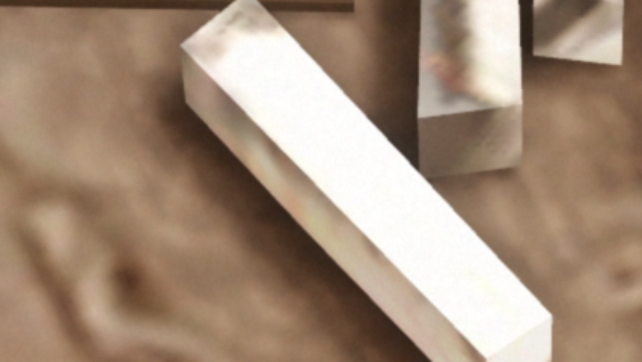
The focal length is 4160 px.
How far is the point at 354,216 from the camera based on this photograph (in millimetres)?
510

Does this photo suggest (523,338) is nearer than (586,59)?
Yes

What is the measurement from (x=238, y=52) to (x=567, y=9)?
0.140 ft

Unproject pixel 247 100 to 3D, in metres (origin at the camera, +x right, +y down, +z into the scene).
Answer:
(-0.009, -0.010, 0.521)

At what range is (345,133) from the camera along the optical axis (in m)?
0.518

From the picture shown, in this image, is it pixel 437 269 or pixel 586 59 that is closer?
pixel 437 269

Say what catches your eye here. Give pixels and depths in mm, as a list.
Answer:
- thin brown rod [193,2]: 544 mm

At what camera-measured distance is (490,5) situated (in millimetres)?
529

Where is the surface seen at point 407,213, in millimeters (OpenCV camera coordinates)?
(11, 4, 510)

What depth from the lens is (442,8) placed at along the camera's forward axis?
52.9 cm

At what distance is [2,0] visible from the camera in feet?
1.790

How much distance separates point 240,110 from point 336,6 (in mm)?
29

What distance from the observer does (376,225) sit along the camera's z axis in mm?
509

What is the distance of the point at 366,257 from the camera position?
0.511m

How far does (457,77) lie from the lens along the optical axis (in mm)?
522

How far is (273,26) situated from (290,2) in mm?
16

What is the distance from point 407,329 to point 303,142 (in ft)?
0.088
